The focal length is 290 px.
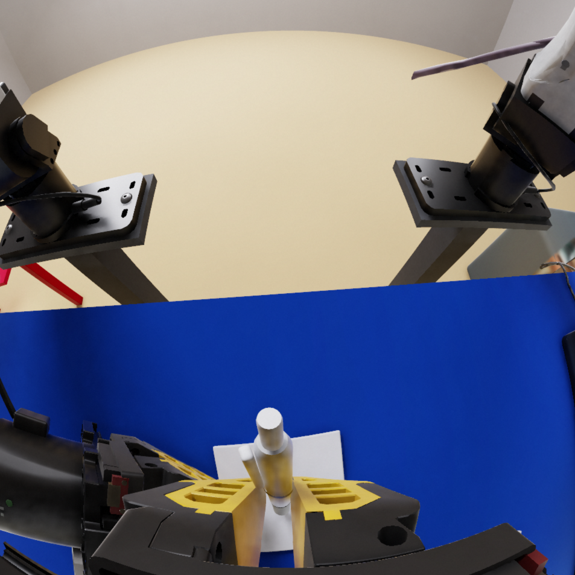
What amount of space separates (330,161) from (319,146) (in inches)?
5.03

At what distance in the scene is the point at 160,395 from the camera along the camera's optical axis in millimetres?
177

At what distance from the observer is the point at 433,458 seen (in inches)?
6.32

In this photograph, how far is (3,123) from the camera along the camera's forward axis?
107 millimetres

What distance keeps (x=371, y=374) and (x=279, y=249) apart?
3.104ft

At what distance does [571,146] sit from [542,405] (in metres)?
0.213

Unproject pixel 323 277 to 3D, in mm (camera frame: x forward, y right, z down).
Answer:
(1061, 133, -38)

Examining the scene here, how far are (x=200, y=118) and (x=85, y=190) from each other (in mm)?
1568

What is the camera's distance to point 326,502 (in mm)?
62

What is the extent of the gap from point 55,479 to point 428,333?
0.788 feet

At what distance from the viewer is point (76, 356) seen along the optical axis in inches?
7.26

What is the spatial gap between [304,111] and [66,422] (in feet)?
5.854

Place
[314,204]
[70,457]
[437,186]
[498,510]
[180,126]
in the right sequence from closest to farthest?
[70,457]
[498,510]
[437,186]
[314,204]
[180,126]

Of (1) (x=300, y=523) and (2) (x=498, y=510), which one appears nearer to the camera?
(1) (x=300, y=523)

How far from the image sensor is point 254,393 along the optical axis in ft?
0.592

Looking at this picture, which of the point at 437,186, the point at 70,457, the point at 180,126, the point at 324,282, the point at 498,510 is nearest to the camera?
the point at 70,457

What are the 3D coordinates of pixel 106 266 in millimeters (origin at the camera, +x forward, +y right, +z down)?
(298, -215, -25)

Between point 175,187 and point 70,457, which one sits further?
point 175,187

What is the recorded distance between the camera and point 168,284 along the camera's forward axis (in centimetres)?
104.0

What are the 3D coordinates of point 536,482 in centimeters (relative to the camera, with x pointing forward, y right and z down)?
(14.1, 21.3, 16.8)

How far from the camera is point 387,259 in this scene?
43.23 inches

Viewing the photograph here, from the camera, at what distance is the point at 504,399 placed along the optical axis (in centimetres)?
17.5

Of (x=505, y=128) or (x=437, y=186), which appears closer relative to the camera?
(x=505, y=128)
